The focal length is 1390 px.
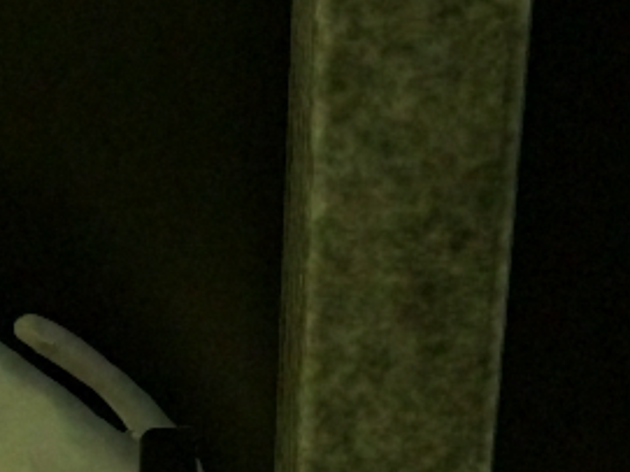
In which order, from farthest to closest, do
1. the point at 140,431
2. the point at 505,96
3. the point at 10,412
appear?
the point at 140,431 → the point at 10,412 → the point at 505,96

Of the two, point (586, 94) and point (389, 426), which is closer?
point (389, 426)

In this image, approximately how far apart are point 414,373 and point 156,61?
7.7cm

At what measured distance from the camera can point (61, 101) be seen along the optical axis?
9.78 inches

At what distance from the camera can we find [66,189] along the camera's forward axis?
25.3cm

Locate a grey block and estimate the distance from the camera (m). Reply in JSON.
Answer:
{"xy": [396, 331], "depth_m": 0.208}

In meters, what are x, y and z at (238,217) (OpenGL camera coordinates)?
(-0.014, 0.003, -0.257)

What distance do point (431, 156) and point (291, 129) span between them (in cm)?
5.0

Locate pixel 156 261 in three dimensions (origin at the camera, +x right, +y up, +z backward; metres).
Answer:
(-0.030, -0.005, -0.258)

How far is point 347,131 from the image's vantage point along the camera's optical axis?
19.9cm

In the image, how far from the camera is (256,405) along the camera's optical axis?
0.27 m

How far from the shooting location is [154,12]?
0.24 m

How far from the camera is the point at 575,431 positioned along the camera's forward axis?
0.27 meters

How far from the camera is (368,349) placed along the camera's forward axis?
20.8 cm

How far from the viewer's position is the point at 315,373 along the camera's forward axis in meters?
0.21

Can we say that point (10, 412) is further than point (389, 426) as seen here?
Yes

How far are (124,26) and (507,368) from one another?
0.10 m
